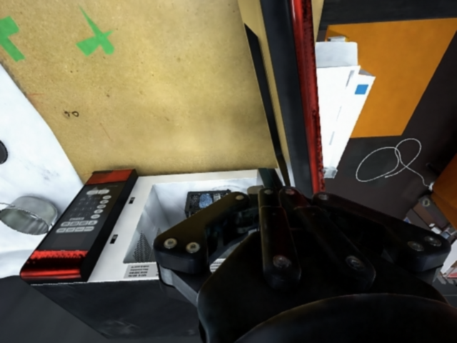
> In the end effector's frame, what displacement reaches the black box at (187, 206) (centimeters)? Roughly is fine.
That's 12 cm to the left, 21 cm down and 28 cm forward.
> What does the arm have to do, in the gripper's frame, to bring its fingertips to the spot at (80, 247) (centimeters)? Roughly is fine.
Roughly 28 cm to the left, 19 cm down and 12 cm forward.
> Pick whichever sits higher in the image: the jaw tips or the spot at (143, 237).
In the image, the jaw tips appear higher than the spot at (143, 237).
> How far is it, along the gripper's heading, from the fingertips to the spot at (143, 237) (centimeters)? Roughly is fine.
21 cm forward.
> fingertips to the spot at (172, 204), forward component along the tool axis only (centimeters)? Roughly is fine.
33 cm from the fingertips.
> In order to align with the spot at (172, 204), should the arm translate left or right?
The answer is left.
